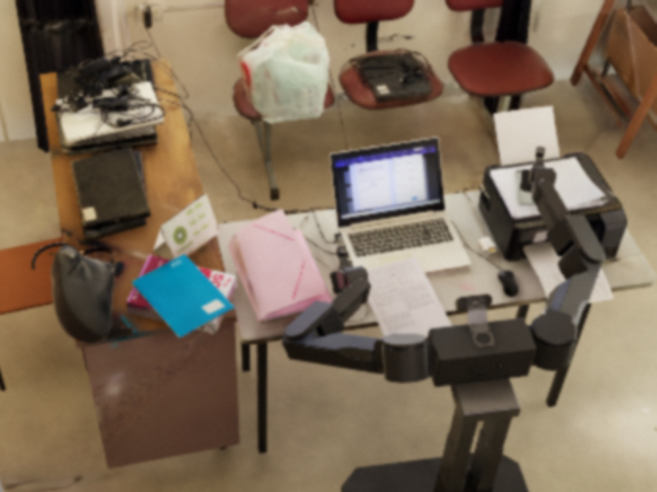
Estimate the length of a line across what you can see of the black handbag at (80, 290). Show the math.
Physical size ≈ 31.2 cm
Edge pixels: (75, 246), (88, 342)
Apparent size = √((88 - 75)² + (342 - 246)²) = 97 px
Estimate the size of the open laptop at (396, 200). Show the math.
Physical size ≈ 39.4 cm
Edge pixels: (388, 144), (406, 259)
Apparent size = √((406 - 388)² + (259 - 144)²) = 116 px
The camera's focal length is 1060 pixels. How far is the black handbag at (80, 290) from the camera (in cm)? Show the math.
Depth = focal length · physical size / apparent size = 1060 · 31.2 / 97 = 340.9 cm
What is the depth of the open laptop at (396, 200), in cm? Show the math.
Depth = focal length · physical size / apparent size = 1060 · 39.4 / 116 = 360.0 cm
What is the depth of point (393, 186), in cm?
358.1
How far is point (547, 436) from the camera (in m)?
3.905
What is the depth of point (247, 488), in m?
3.769
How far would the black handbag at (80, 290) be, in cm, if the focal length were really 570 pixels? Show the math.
Depth = focal length · physical size / apparent size = 570 · 31.2 / 97 = 183.3 cm
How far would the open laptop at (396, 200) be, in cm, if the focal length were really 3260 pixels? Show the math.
Depth = focal length · physical size / apparent size = 3260 · 39.4 / 116 = 1107.3 cm
